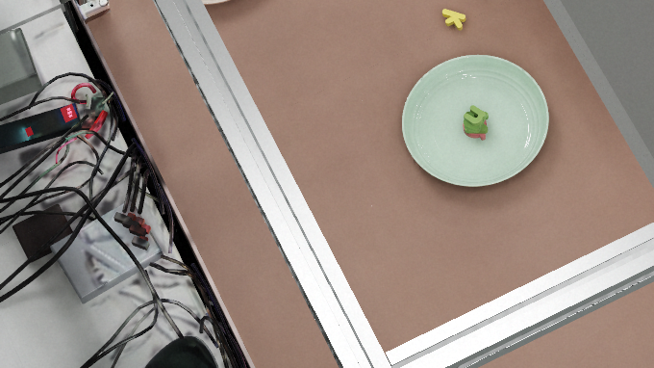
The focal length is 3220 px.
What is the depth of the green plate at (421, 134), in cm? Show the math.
Real size ≈ 20.0 cm
Edges: (402, 120), (549, 120)
Size in the image = 549 - 402 = 147 px
Depth = focal length · real size / size in the image = 3220 · 20.0 / 147 = 438.1 cm
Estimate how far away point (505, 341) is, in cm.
298.9
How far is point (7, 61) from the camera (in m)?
4.427
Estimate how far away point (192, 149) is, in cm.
438.9
